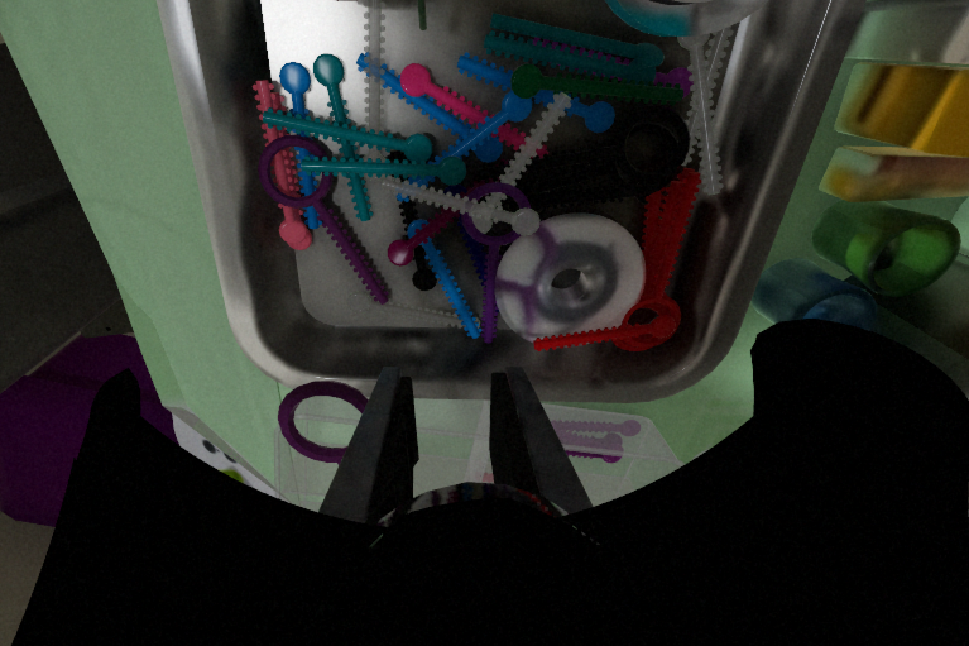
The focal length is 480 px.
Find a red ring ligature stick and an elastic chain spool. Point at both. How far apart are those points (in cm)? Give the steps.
Red ring ligature stick: at (680, 216), depth ≈ 18.5 cm
Elastic chain spool: at (620, 290), depth ≈ 20.0 cm
Offset in the image plane ≈ 3.3 cm
Depth offset = 20.0 - 18.5 = 1.5 cm
Distance = sqrt(offset in the image plane^2 + depth offset^2) = sqrt(3.3^2 + 1.5^2) = 3.6 cm
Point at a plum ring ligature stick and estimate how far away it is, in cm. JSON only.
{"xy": [264, 162], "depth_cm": 17.5}
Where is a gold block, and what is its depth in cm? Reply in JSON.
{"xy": [962, 115], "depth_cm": 14.2}
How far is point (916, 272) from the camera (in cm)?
18.1
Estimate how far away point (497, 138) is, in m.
0.180
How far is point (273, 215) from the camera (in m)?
0.194
